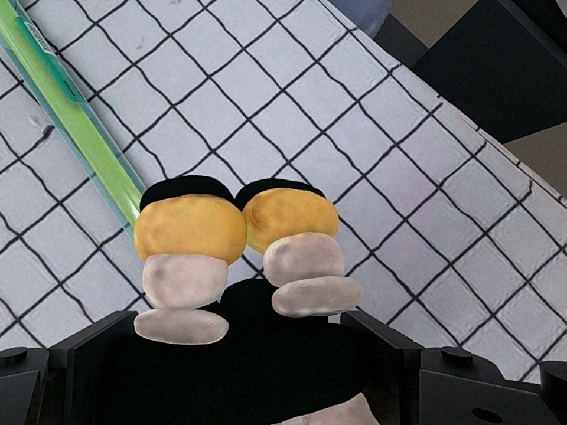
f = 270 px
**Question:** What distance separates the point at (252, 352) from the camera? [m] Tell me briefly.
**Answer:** 0.069 m or so.

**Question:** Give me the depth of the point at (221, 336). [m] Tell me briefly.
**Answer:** Looks like 0.065 m.

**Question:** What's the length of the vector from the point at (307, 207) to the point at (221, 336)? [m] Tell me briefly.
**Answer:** The distance is about 0.046 m.

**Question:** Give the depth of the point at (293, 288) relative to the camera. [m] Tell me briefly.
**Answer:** 0.077 m, roughly.

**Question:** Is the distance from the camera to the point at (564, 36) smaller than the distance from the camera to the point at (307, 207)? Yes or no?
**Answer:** no

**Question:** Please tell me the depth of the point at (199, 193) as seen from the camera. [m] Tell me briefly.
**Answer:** The depth is 0.077 m.

